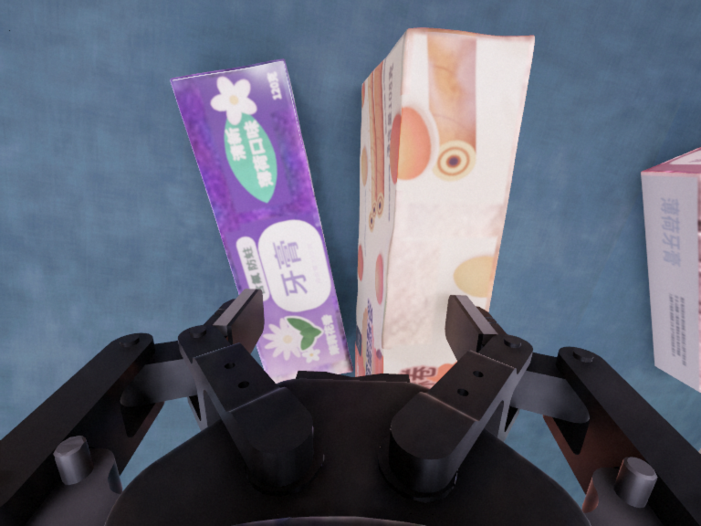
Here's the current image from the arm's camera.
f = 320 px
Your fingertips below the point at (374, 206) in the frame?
yes
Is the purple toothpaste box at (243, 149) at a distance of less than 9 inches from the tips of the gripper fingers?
yes
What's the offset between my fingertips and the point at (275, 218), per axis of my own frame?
1.8 inches left; 1.4 inches up; 1.4 inches forward
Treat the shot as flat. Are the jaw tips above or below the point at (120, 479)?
above
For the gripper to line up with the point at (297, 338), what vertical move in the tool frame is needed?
1.6 inches down
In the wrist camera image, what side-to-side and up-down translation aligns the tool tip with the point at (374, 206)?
0.4 inches right; 1.7 inches up
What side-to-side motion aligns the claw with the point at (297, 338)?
1.4 inches left
